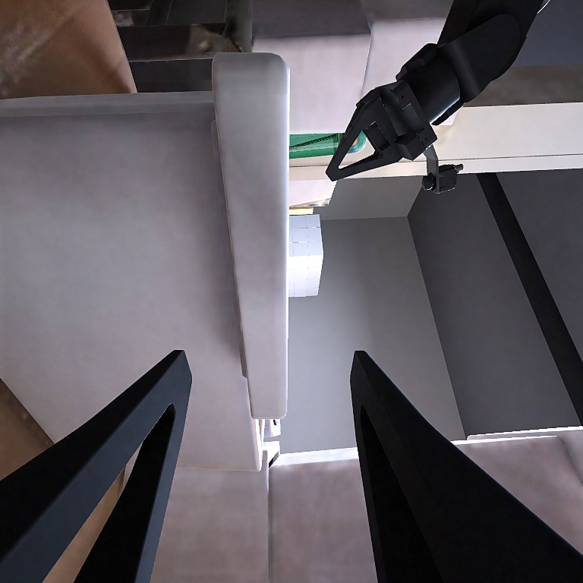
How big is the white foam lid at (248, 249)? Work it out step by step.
True span ≈ 11.7 cm
Edge pixels: (248, 393), (250, 52)
Apparent span = √((250 - 248)² + (393 - 52)²) = 341 px
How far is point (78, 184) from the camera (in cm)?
11.6
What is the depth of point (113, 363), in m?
0.175
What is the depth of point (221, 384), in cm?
18.3
